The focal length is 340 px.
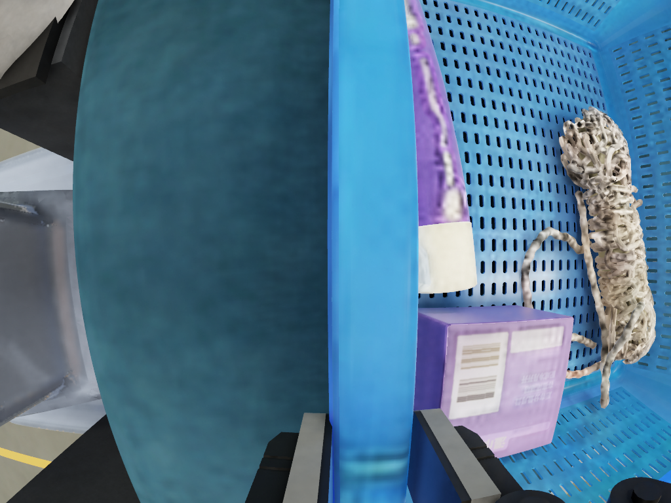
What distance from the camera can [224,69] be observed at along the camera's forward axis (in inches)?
6.35

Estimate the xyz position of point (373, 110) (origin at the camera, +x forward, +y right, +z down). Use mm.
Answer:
(63, 7, -28)

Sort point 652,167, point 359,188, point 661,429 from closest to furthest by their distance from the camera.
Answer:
point 359,188
point 661,429
point 652,167

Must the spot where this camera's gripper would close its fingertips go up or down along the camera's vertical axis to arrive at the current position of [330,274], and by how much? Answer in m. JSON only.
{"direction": "up", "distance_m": 0.043}

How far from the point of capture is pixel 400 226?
0.063 metres

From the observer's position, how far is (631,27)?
0.503 ft

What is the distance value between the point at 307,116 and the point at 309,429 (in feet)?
0.484

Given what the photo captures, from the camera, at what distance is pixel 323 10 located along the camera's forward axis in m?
0.168

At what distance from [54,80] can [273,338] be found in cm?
24.1

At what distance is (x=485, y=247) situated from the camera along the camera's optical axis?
0.566 feet

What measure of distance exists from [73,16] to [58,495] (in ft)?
1.361

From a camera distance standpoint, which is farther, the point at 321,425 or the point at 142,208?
the point at 142,208

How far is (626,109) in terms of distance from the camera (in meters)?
0.179

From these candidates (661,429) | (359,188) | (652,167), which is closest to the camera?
(359,188)

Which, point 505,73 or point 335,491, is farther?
point 505,73

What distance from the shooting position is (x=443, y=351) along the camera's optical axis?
0.397 feet

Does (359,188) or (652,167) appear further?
(652,167)

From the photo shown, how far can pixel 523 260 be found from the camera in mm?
176

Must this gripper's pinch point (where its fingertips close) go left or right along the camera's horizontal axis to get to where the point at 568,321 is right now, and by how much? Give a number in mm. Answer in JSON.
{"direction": "right", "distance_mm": 96}

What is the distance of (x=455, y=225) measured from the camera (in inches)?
5.41

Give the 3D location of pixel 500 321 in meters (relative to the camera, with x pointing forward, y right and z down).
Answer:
(0.124, 0.066, 0.028)

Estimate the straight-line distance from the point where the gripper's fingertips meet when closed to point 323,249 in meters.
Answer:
0.111

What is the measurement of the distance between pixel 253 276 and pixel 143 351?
7.3cm

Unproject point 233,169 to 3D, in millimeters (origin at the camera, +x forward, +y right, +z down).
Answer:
(162, -51, -40)

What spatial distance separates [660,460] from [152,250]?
0.299 meters

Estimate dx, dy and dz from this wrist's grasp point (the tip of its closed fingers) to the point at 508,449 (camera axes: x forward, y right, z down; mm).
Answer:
(55, 69, 41)

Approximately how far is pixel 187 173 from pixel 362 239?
0.428ft
